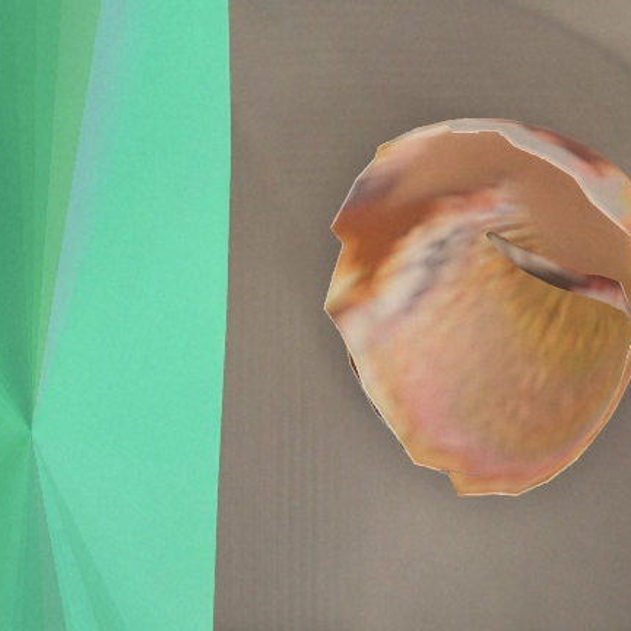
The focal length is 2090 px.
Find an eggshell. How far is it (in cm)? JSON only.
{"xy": [421, 297], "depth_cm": 27.7}
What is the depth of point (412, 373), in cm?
27.3
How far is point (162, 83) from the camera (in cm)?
17.2
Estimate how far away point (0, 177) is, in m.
0.145
